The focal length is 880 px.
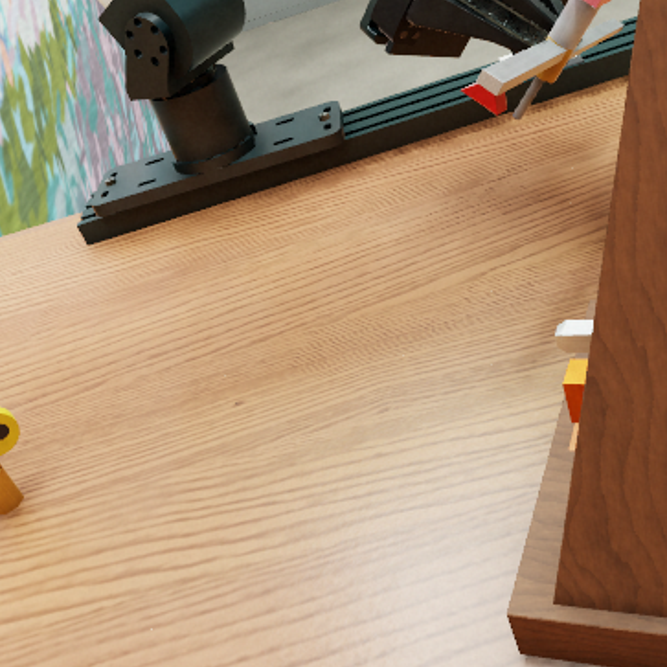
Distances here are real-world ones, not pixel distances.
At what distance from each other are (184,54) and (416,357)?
0.286 metres

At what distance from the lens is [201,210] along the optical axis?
682 mm

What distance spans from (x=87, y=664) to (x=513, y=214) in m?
0.336

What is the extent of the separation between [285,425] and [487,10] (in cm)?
22.8

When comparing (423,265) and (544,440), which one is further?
(423,265)

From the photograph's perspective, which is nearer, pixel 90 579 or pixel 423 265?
pixel 90 579

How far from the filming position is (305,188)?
65.5 centimetres

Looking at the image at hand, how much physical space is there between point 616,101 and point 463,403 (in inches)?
12.25

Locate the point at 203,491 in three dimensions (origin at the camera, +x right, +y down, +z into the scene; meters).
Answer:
(-0.060, 0.073, 0.419)

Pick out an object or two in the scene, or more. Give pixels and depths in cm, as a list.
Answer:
- rod (568, 30): 38.5 cm

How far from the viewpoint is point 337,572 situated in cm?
35.3

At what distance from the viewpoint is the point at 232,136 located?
656 millimetres

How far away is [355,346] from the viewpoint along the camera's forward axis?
0.472 m

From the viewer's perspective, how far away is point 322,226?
23.47 inches

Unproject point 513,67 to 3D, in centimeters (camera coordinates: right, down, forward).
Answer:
(7.1, -10.5, 34.3)

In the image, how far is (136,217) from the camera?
0.684 meters

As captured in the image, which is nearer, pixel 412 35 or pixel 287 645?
pixel 287 645

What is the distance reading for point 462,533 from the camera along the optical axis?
13.67 inches
